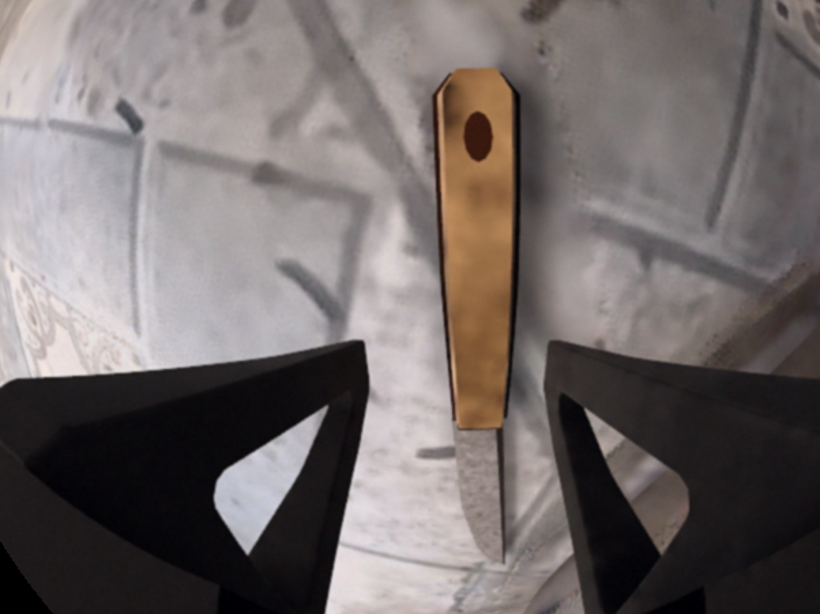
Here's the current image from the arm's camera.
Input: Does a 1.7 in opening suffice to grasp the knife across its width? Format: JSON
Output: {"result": true}
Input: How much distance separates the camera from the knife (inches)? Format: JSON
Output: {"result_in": 3.3}
